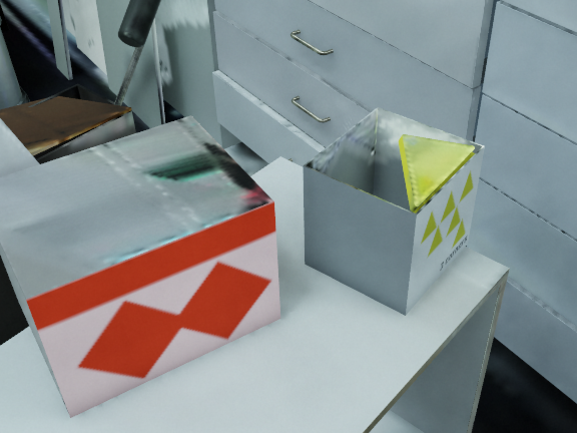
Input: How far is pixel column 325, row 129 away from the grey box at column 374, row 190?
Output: As the crow flies, pixel column 325, row 129 to the grey box at column 374, row 190 is 70.6 centimeters.
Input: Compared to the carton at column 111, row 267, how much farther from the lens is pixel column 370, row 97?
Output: The depth of pixel column 370, row 97 minus the depth of the carton at column 111, row 267 comes out to 78.0 centimeters.
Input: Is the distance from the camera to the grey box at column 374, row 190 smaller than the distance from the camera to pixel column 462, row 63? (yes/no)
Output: Yes
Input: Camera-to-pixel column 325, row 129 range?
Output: From the viewpoint of this photo, pixel column 325, row 129 is 144.1 centimeters away.
